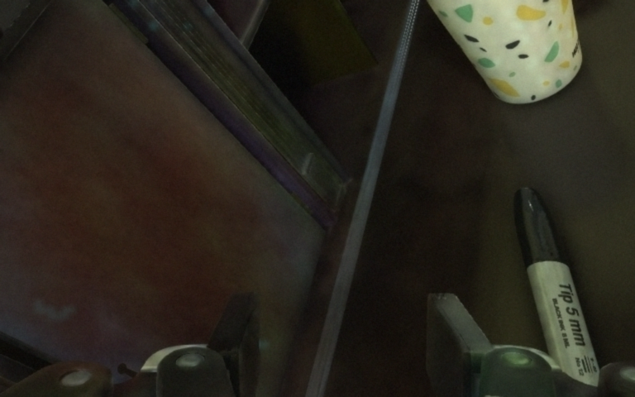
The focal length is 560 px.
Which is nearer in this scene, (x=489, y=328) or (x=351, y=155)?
(x=489, y=328)

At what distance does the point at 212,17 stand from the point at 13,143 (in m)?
0.137

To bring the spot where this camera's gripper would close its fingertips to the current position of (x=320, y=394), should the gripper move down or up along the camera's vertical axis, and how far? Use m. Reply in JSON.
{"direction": "down", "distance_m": 0.078}

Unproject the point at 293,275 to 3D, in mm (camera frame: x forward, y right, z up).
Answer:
(359, -15, -49)

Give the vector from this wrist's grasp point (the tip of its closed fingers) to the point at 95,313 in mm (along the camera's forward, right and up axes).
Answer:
(96, -103, -15)

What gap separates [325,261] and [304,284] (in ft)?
0.073

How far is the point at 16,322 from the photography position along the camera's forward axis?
0.710ft

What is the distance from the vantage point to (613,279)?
27.3 centimetres

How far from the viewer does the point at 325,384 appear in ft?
1.072

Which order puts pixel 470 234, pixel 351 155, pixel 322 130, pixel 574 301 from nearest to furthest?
pixel 574 301
pixel 470 234
pixel 351 155
pixel 322 130

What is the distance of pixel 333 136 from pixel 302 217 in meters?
0.106

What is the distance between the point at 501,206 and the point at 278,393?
0.563 ft

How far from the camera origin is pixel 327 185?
0.391 m

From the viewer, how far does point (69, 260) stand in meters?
0.237

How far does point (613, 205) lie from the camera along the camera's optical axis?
296 mm

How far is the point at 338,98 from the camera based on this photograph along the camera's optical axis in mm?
484

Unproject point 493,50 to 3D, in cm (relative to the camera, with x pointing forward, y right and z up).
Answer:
(33.6, 10.4, 8.8)

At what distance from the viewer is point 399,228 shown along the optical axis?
0.367 meters

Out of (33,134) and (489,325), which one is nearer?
(33,134)

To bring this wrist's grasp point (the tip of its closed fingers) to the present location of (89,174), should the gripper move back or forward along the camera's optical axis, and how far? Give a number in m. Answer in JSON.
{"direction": "forward", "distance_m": 0.102}

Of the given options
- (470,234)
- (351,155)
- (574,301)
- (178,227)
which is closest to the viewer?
(574,301)

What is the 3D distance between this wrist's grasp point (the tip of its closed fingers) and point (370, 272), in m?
0.212

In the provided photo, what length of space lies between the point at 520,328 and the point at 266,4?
0.804ft

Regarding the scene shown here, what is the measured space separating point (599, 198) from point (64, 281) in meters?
0.267

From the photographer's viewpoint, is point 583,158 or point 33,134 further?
point 583,158

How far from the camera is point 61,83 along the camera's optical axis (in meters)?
0.244

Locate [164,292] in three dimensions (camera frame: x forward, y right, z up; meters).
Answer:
(0.275, -0.074, -0.046)
